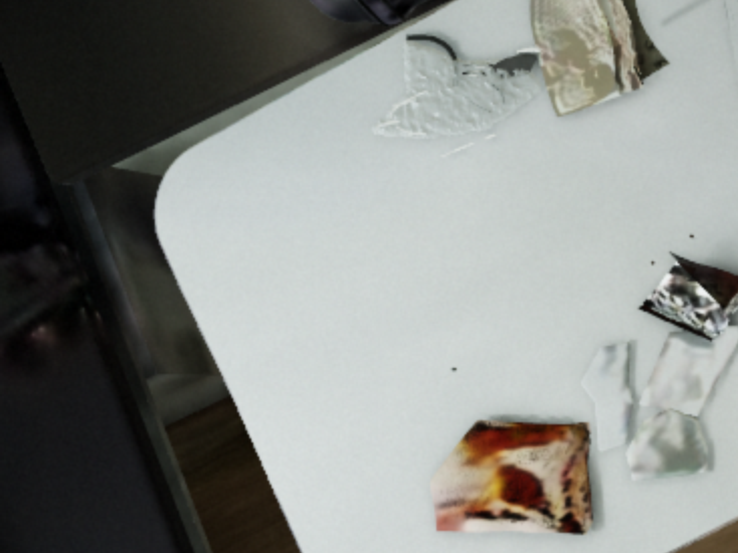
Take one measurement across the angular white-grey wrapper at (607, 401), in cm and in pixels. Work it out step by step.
Actual span ≈ 12.8 cm
Endpoints: (604, 346), (611, 448)
Span in the image = √((611 - 604)² + (448 - 346)²) = 102 px
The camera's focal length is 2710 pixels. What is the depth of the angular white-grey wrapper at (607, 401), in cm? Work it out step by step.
Depth = focal length · actual span / span in the image = 2710 · 12.8 / 102 = 340.1 cm
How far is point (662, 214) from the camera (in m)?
3.422
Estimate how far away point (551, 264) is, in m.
3.448
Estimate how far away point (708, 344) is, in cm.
338.3
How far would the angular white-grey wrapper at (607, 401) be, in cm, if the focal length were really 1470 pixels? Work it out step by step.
Depth = focal length · actual span / span in the image = 1470 · 12.8 / 102 = 184.5 cm
